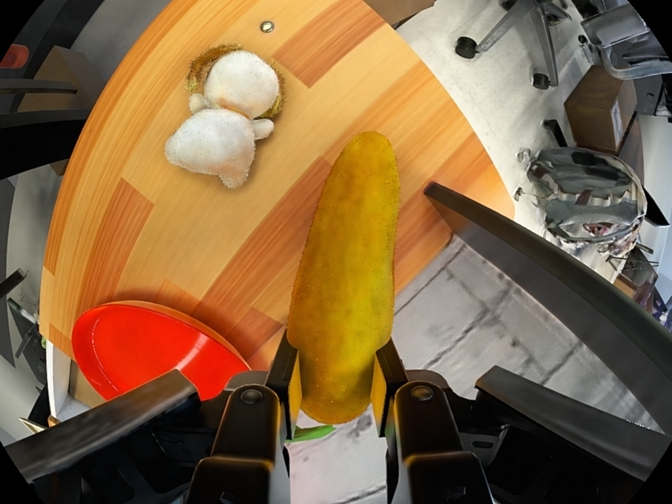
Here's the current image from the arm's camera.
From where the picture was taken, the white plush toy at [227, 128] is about 9.4 cm away.
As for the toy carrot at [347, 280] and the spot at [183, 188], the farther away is the spot at [183, 188].
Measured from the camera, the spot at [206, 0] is 8.7 cm away.
